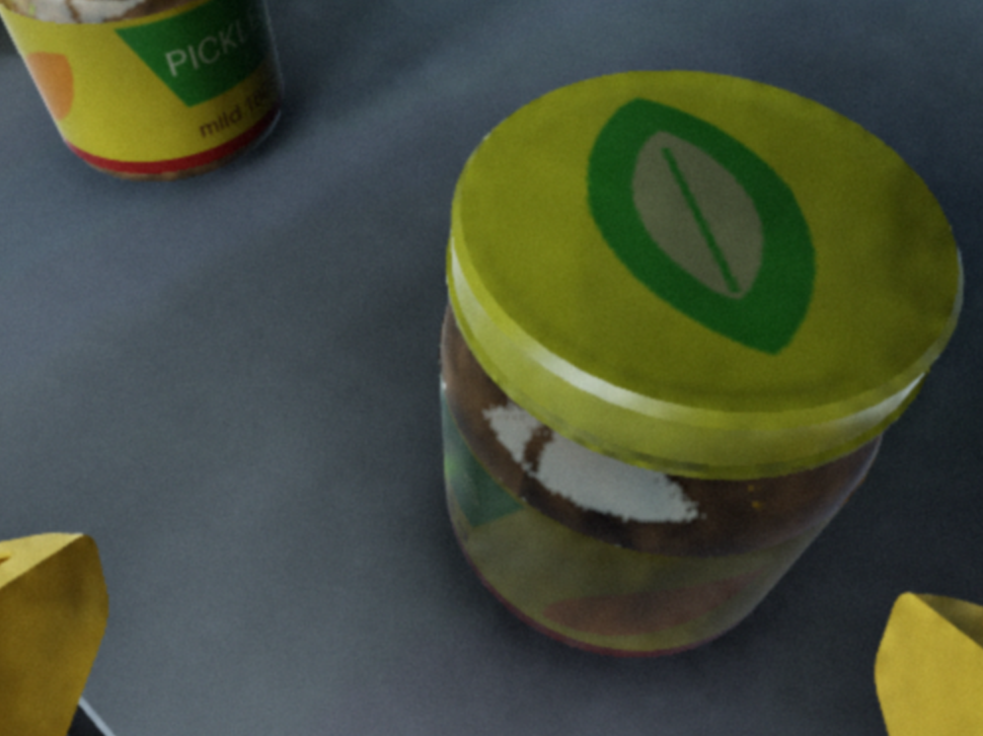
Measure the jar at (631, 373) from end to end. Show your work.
True size ≈ 9.2 cm
Edges: (494, 595), (804, 97)
Size in the image = √((804 − 494)² + (595 − 97)²) = 587 px
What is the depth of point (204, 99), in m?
0.207
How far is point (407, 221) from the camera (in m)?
0.215
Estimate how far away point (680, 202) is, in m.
0.100
